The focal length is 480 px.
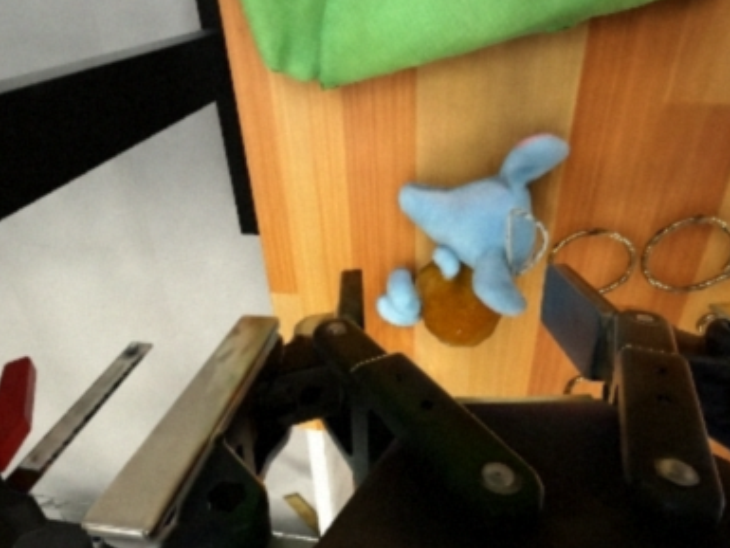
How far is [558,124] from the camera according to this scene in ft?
0.606

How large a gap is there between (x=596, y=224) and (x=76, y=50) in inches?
35.39

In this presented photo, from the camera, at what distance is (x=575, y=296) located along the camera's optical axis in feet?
0.463

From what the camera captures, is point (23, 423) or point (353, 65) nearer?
point (353, 65)

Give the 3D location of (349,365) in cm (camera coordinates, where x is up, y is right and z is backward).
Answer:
(-1.9, -0.3, -10.3)

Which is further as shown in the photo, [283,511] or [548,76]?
[283,511]

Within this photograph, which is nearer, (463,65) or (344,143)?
(463,65)

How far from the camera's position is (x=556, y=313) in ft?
0.508

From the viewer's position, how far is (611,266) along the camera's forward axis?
0.214 metres

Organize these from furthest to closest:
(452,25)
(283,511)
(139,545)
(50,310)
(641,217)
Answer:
1. (283,511)
2. (50,310)
3. (641,217)
4. (452,25)
5. (139,545)

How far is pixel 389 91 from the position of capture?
188 millimetres

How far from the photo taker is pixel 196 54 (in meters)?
0.592

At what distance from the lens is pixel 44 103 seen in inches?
14.79

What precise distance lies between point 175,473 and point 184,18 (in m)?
0.826

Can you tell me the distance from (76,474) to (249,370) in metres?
1.798

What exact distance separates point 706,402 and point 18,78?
1.633 feet

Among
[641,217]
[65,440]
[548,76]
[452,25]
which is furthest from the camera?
[65,440]

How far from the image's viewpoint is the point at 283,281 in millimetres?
249

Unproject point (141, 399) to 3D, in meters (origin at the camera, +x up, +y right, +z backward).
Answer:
(-0.324, -0.587, -1.272)

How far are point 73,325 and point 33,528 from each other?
1.045 metres

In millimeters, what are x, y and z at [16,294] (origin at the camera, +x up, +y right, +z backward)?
(-46, -831, -1138)

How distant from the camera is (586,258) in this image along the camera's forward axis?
0.701ft

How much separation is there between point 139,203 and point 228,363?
94.9 cm
